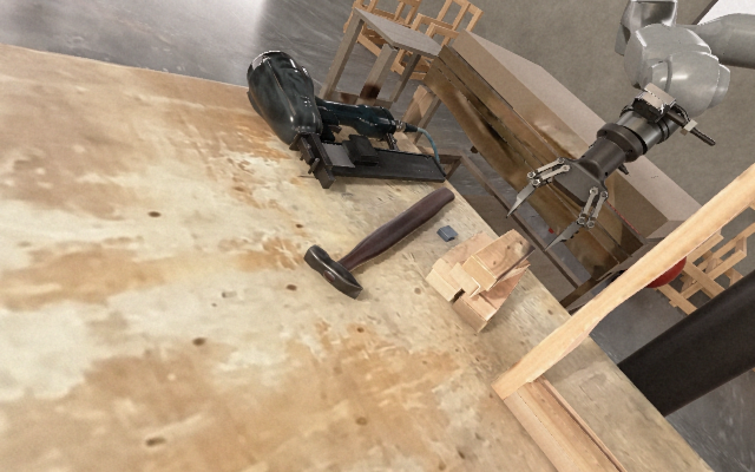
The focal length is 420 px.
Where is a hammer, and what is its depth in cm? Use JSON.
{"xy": [441, 195], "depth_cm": 78.9}
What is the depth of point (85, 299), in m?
0.358
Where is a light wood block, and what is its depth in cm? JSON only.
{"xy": [485, 260], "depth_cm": 54.0}
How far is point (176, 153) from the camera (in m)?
0.552
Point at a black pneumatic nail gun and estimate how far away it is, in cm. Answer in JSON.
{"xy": [308, 118], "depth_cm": 66.1}
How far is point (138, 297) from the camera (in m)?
0.381
